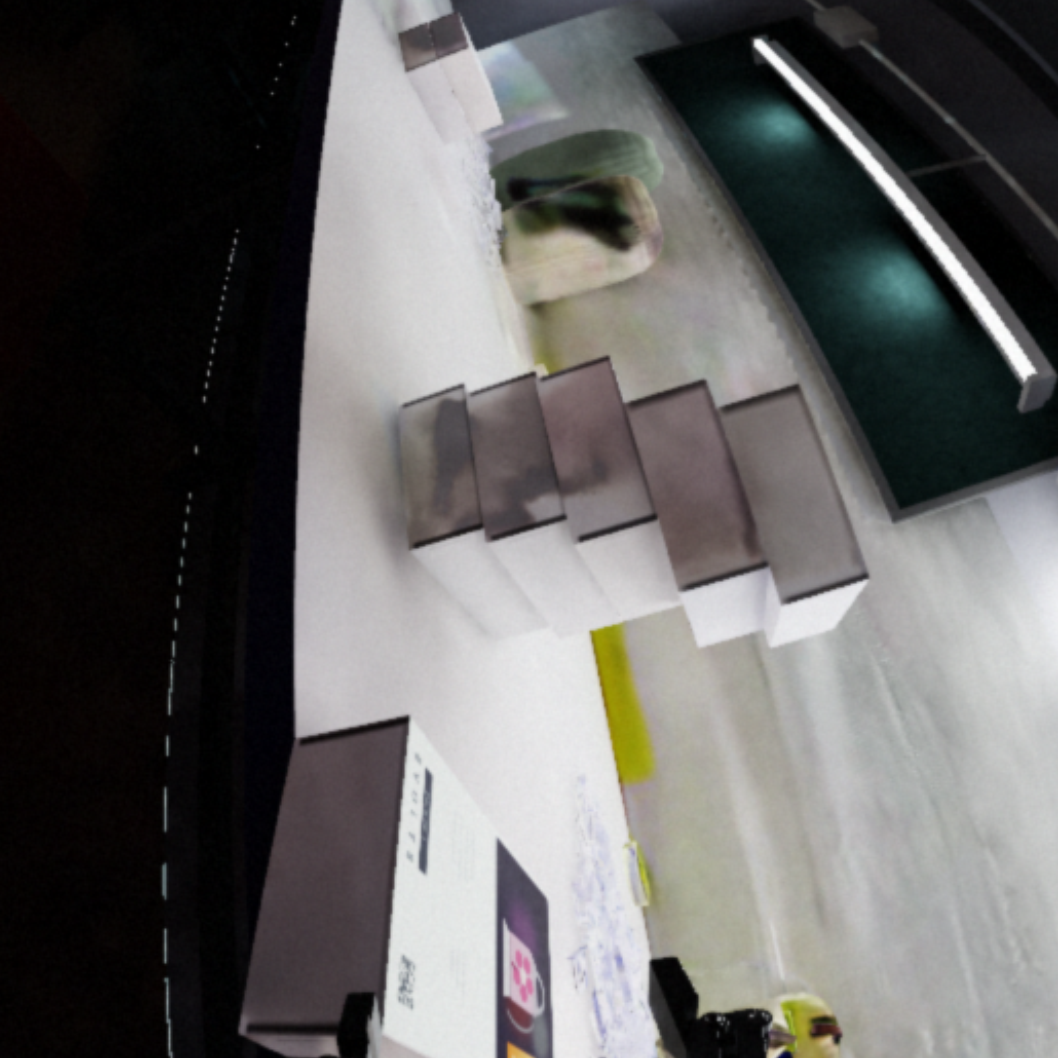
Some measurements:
Work out which of the box at [697, 448] and the bag at [584, 222] is closer to the camera.
[a] the bag [b] the box
[b] the box
How wide is the box at [697, 448], so I know how far to open the claw?
[a] 31 mm [b] 50 mm
[b] 50 mm
